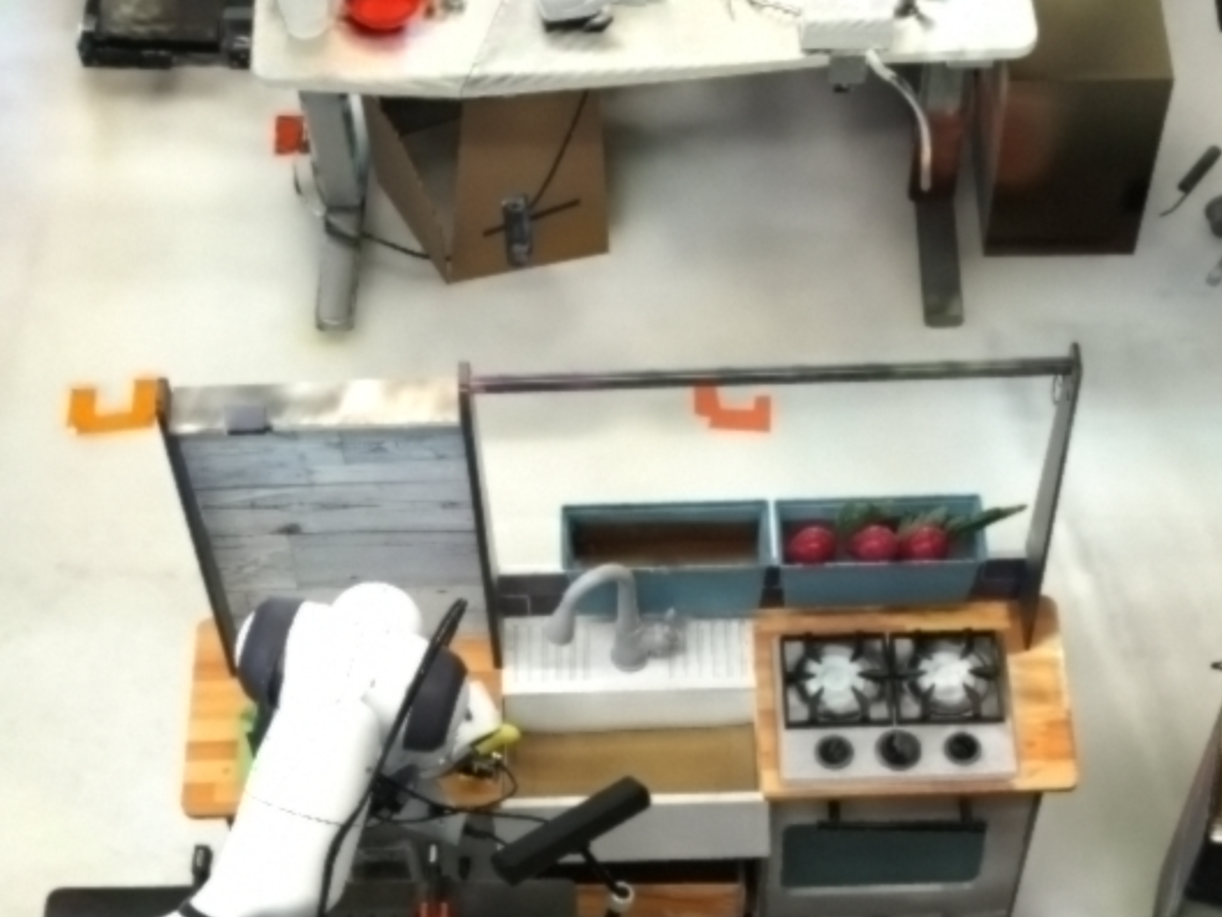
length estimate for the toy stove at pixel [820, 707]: 0.3m
